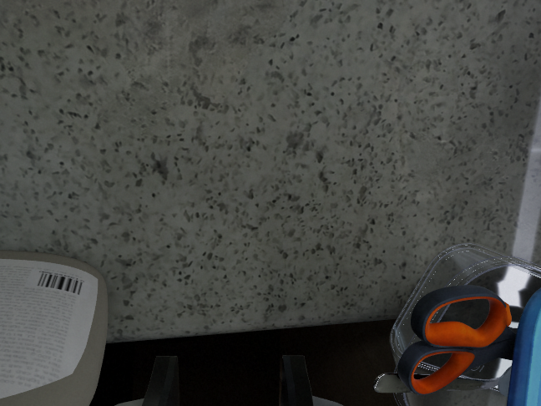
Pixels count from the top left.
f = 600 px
- So how far away from us is the surface at (490, 39) in this picture? A rough figure will do. Reply in plain English.
- I'd say 35 cm.
- Please report the distance between the lens and the surface at (159, 304). A rough figure will do. Reply in plain English.
- It's roughly 39 cm from the lens.
- Should you shift left or right to be lined up with the surface at (490, 39)? Reply in plain English.
- From what I can see, right.
- Tell me whether the hand should shift up or down, as the wrist camera sees it, to point at the surface at (490, 39). Reply in plain English.
- Up, in its own frame.
- If you want to line up with the surface at (159, 304), is it a left or a right move? Reply in plain English.
- Pretty sure it's left.
